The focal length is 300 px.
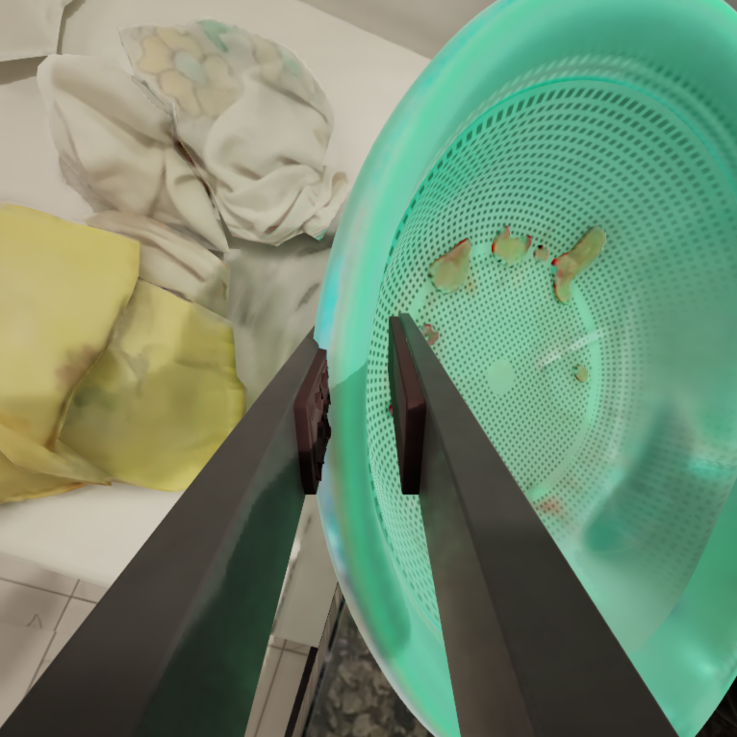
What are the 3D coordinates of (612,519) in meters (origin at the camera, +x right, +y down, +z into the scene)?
(0.169, 0.105, 0.209)

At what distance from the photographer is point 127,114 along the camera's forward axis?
25.6 cm

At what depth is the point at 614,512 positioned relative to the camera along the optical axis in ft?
0.693

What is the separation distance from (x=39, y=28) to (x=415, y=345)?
1.850 ft

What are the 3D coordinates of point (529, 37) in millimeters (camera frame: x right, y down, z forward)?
(45, -92, 84)

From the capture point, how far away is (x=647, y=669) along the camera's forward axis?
0.466 feet

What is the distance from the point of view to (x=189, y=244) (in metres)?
0.276

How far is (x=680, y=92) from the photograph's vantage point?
0.133 metres

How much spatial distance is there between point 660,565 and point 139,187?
483 millimetres

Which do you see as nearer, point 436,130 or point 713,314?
point 436,130

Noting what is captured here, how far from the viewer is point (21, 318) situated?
23.3cm

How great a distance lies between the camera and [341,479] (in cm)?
6.7

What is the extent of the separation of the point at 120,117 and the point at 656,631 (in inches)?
20.18

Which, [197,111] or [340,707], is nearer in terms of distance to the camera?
[340,707]

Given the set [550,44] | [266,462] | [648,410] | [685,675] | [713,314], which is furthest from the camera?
[648,410]

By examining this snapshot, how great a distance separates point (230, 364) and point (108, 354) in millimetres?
101

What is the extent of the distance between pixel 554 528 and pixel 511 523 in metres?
0.239

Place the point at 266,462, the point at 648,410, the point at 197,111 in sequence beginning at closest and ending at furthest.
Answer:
1. the point at 266,462
2. the point at 648,410
3. the point at 197,111

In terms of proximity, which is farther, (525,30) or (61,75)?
(61,75)

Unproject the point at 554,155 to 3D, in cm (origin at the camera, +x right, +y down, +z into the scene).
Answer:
(9.8, -11.2, 15.9)

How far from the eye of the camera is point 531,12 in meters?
0.080

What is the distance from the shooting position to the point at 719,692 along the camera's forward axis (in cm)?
13.6

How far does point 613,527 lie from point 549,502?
39 mm
